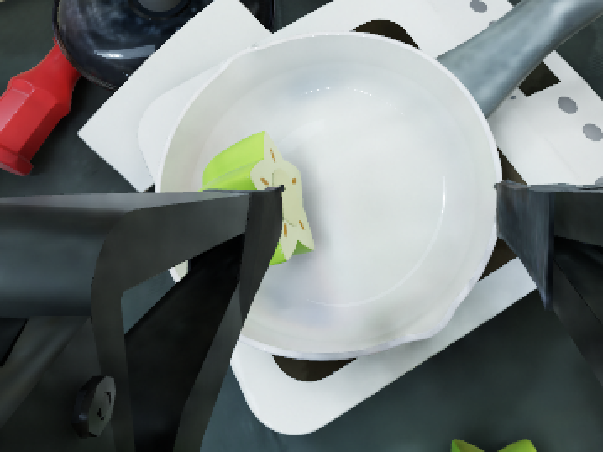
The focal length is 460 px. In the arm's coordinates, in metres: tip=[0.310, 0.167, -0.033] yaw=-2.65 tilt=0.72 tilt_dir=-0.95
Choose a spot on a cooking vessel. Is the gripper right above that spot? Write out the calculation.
Cooking vessel: at (319, 98)
Spot straight below the gripper: (393, 237)
Error right in the picture ~ -0.028 m
Error up in the picture ~ 0.059 m
Picture right, in the arm's axes = (cos(yaw), sin(yaw)) = (cos(-2.65), sin(-2.65)) = (-0.882, -0.472)
Picture up, in the arm's axes = (-sin(yaw), cos(yaw)) = (0.472, -0.882)
Move = error right * picture right + error up * picture up = -0.028 * (-0.882, -0.472) + 0.059 * (0.472, -0.882) = (0.053, -0.039) m
Target = tip + move = (0.310, 0.167) + (0.053, -0.039) = (0.363, 0.128) m
Distance to move = sqrt(0.053**2 + (-0.039)**2) = 0.066 m
Lined up (within 0.02 m)? 0.066 >= 0.02, so no
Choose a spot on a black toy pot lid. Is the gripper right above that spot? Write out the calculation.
Black toy pot lid: at (91, 5)
Spot straight below the gripper: (393, 237)
Error right in the picture ~ -0.152 m
Error up in the picture ~ 0.125 m
Picture right, in the arm's axes = (cos(yaw), sin(yaw)) = (cos(-2.65), sin(-2.65)) = (-0.882, -0.472)
Picture up, in the arm's axes = (-sin(yaw), cos(yaw)) = (0.472, -0.882)
Move = error right * picture right + error up * picture up = -0.152 * (-0.882, -0.472) + 0.125 * (0.472, -0.882) = (0.193, -0.039) m
Target = tip + move = (0.310, 0.167) + (0.193, -0.039) = (0.503, 0.128) m
Distance to move = sqrt(0.193**2 + (-0.039)**2) = 0.197 m
Lined up (within 0.02 m)? 0.197 >= 0.02, so no
